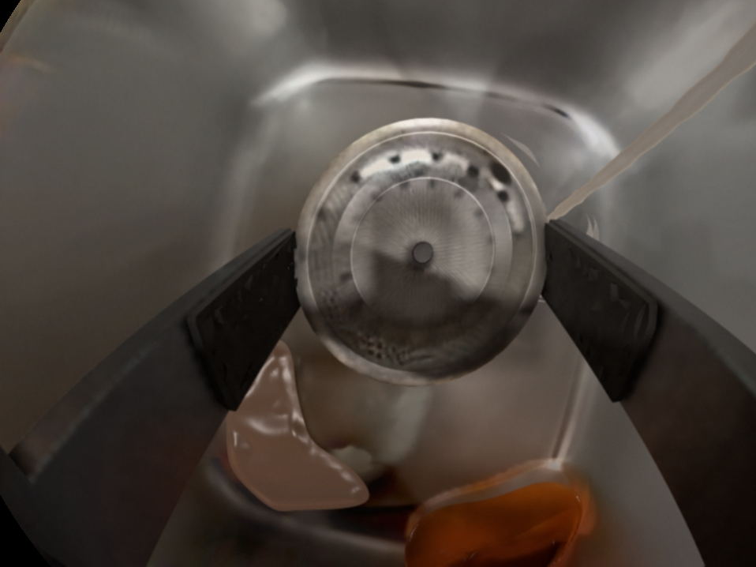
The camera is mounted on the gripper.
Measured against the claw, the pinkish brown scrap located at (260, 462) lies left.
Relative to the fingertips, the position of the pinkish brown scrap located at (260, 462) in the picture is lower.
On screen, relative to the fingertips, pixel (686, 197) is higher.
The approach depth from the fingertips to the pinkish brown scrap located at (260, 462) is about 1.8 in.
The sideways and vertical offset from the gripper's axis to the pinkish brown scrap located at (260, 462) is 5.0 in left and 7.9 in down.
